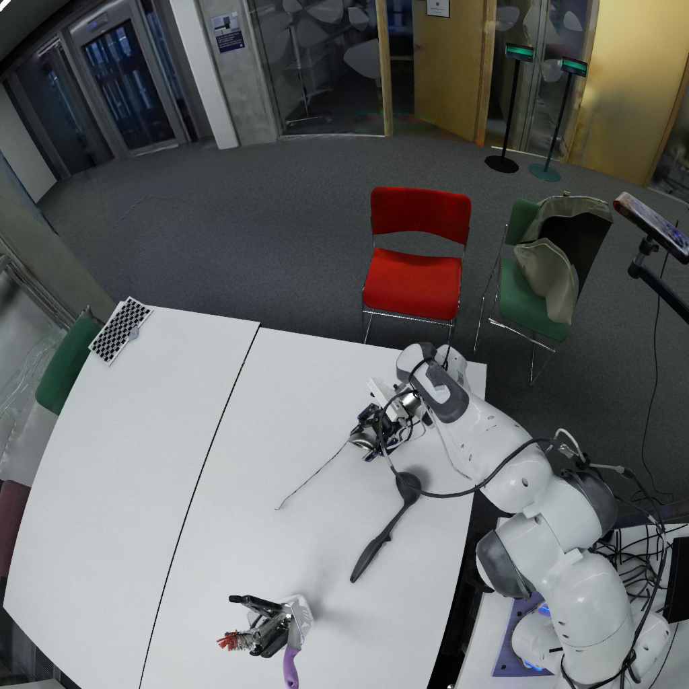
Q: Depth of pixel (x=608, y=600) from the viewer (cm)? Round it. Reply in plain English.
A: Around 24 cm.
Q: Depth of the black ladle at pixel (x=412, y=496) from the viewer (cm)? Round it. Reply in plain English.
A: Around 80 cm.
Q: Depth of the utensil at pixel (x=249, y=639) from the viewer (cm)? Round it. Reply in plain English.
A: Around 48 cm.
